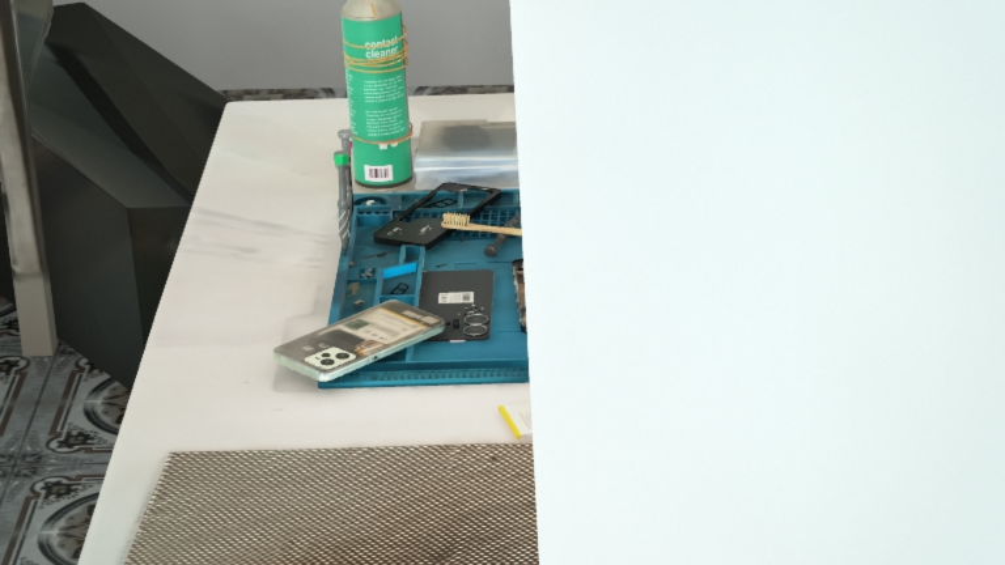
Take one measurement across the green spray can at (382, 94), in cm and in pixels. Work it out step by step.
Physical size ≈ 6.3 cm
Endpoints: (348, 97), (408, 93)
Size in the image = √((408 − 348)² + (97 − 93)²) = 60 px
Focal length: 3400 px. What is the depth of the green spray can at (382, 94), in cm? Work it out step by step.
Depth = focal length × physical size ÷ size in the image = 3400 × 6.3 ÷ 60 = 357.0 cm
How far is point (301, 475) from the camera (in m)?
3.013
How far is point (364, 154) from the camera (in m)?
3.602
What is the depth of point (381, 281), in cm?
336.9
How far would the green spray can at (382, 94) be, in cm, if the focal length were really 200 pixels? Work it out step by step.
Depth = focal length × physical size ÷ size in the image = 200 × 6.3 ÷ 60 = 21.0 cm
